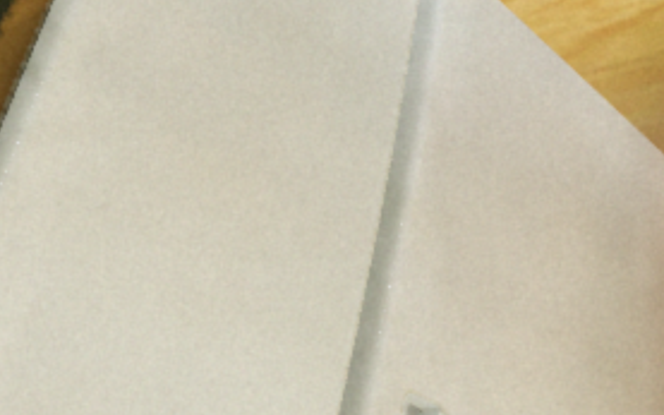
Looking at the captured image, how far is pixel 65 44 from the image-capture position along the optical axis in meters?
0.34

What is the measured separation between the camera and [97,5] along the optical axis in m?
0.36

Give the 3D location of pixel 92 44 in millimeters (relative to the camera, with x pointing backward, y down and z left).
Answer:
(-352, -51, 73)

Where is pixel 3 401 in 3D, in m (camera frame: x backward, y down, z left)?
(-0.313, 0.053, 0.088)

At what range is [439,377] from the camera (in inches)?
17.02

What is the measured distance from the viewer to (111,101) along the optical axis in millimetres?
352

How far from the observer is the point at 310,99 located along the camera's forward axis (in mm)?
415

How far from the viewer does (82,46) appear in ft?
1.15

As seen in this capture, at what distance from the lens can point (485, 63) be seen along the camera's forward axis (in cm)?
49.9

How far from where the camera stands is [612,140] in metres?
0.57

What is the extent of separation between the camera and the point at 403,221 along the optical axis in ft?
1.43
